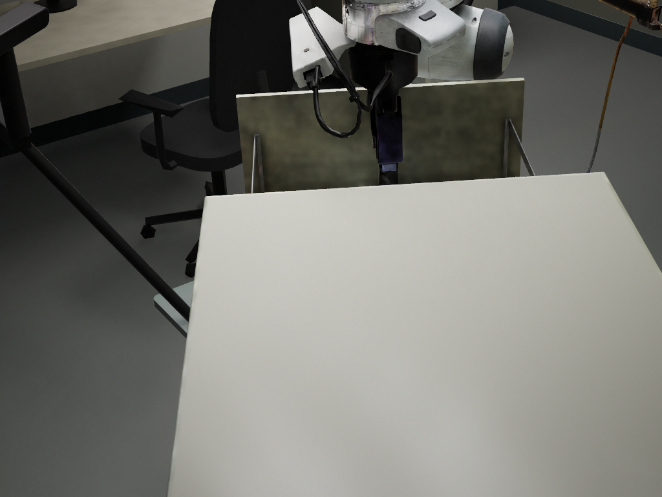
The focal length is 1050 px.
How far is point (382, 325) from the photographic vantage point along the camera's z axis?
80.7 centimetres

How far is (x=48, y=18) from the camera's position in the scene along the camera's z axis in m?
1.46

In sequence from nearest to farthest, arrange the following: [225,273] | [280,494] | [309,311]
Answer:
[280,494] < [309,311] < [225,273]

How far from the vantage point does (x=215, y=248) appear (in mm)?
916

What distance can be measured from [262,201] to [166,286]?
111.6cm

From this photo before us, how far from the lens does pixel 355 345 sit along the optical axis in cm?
78.7

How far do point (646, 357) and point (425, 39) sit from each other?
0.43 m

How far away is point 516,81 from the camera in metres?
1.26

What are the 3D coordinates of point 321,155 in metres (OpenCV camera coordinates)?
(-0.012, -0.115, 1.301)

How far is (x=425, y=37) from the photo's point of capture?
105.7 cm

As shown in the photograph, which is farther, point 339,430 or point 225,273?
point 225,273

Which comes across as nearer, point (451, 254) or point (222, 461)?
point (222, 461)

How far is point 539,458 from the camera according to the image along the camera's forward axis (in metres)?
0.68

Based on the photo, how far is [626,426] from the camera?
0.70 meters

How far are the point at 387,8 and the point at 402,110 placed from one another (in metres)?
0.22

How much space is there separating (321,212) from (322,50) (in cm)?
20.4

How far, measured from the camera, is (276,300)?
2.767ft

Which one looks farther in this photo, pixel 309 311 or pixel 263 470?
pixel 309 311

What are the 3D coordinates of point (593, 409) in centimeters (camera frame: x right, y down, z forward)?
(17.7, 10.9, 71.3)

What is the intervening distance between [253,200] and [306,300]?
0.581 feet

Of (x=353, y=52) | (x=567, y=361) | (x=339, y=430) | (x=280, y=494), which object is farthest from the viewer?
(x=353, y=52)

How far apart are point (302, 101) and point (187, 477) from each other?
67.3cm

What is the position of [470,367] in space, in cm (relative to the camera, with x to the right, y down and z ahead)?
(10.0, 8.6, 75.8)
